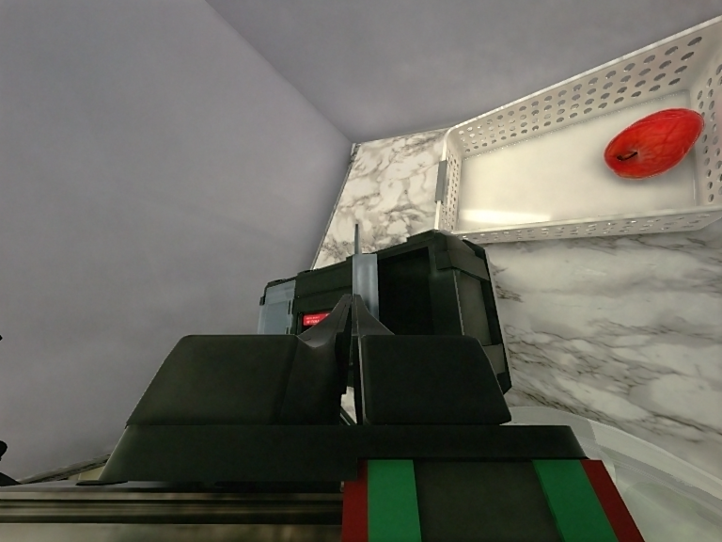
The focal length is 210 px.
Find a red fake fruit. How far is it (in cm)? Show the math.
Position in the image: (668, 135)
Edges: (641, 119), (671, 168)
Apparent size = √((671 - 641)² + (168 - 119)²) = 57 px
Real size ≈ 6.6 cm
Distance from the camera = focal length · real size / apparent size = 210 · 6.6 / 57 = 24.3 cm
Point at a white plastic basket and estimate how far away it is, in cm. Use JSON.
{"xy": [570, 167], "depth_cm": 32.4}
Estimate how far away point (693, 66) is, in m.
0.246
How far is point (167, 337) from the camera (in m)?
0.540
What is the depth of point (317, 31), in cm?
39.4
